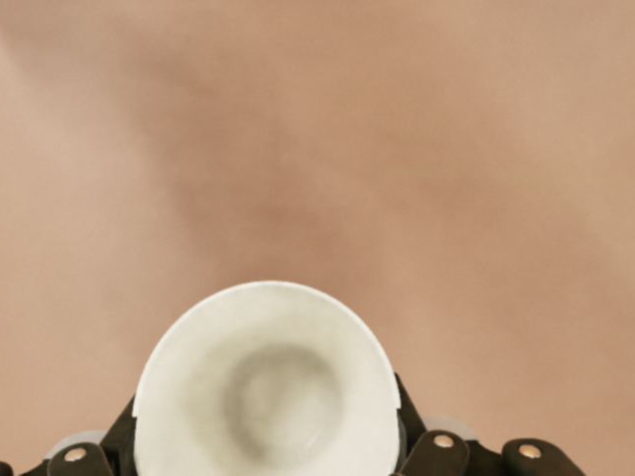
Is the spot at (x=28, y=289) further away from the camera than the spot at (x=373, y=342)? Reply YES or NO. -> YES
Camera-to-spot at (x=209, y=412) range? -> 18.0 cm
Is the distance from the camera to the spot at (x=64, y=321) greater than the distance to the spot at (x=349, y=114)? Reply YES or NO. -> NO
Tell me the distance between the camera and the spot at (x=136, y=33). -> 27.1 cm
Say the depth of the spot at (x=424, y=377). -> 22.0 cm
Work out how far the spot at (x=28, y=289) is from the spot at (x=349, y=114). -> 19.9 cm
